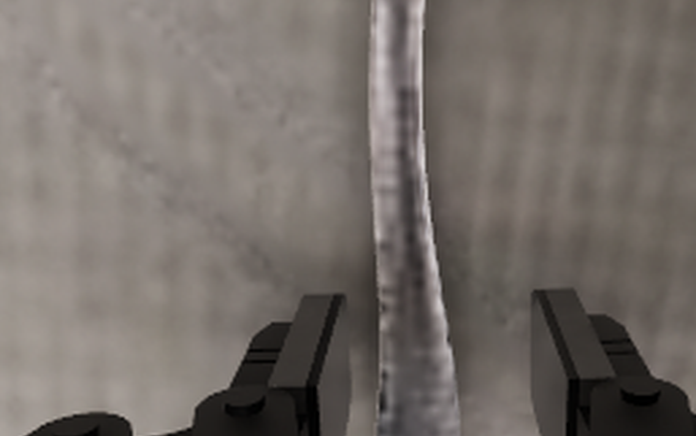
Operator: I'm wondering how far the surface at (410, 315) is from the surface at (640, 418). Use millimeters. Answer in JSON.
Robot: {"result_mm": 76}
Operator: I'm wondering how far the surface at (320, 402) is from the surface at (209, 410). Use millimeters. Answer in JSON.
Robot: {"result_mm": 16}
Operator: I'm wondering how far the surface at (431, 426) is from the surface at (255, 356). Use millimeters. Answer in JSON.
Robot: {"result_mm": 57}
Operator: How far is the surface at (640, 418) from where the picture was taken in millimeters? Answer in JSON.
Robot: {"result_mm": 106}
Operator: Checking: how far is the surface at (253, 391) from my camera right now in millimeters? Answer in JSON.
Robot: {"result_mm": 116}
